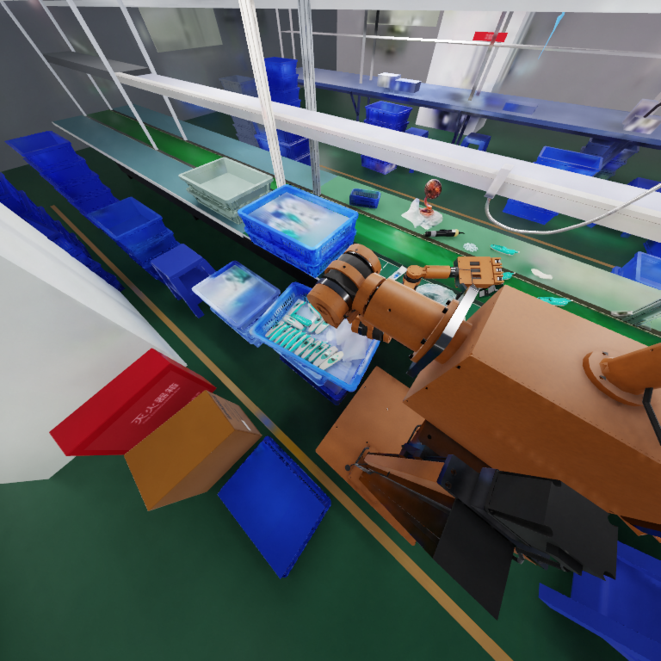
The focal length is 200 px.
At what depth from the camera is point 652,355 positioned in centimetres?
20.3

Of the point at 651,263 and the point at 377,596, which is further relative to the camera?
the point at 651,263

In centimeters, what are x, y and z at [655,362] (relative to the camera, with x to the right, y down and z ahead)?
(32.7, 3.2, 20.1)

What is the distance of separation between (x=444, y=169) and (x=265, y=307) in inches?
50.41

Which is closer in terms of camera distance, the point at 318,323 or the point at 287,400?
the point at 318,323

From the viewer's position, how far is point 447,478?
0.980 ft

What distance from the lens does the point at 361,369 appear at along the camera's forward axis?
91.9 cm

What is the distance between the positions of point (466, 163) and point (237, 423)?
5.144 feet

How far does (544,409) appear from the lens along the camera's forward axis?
24.2cm

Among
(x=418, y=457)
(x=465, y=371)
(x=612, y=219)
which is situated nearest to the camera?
(x=465, y=371)

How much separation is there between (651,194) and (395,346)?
1.31 metres

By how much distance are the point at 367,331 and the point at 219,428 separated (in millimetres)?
875

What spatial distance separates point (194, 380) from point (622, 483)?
1593mm

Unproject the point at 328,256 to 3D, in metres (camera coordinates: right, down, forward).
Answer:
(-0.012, -0.395, 1.073)

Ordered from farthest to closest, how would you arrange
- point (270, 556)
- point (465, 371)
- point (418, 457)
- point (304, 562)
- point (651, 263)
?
point (651, 263), point (304, 562), point (270, 556), point (418, 457), point (465, 371)

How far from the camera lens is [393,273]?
1.14 metres

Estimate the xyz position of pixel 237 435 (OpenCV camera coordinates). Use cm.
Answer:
(-48.7, 54.6, 104.3)

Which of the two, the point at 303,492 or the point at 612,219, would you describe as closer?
the point at 612,219

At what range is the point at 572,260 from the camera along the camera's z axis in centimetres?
118.2

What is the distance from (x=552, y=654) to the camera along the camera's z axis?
0.91m

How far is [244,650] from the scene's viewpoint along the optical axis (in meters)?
0.93

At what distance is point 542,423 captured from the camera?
260 mm

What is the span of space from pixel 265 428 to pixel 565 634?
5.876 ft
